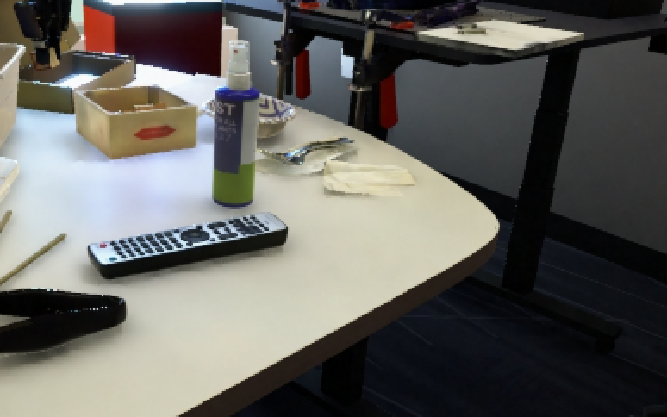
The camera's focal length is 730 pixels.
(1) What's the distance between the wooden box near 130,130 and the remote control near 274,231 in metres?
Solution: 0.330 m
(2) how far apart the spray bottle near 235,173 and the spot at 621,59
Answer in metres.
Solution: 1.963 m
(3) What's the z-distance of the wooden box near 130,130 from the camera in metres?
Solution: 0.990 m
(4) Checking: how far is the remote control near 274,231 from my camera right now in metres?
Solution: 0.774 m
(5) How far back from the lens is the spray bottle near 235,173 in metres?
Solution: 0.856 m
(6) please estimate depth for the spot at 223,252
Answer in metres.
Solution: 0.747 m
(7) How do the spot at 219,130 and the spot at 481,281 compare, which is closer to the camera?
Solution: the spot at 219,130
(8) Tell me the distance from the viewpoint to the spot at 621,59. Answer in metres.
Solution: 2.449 m
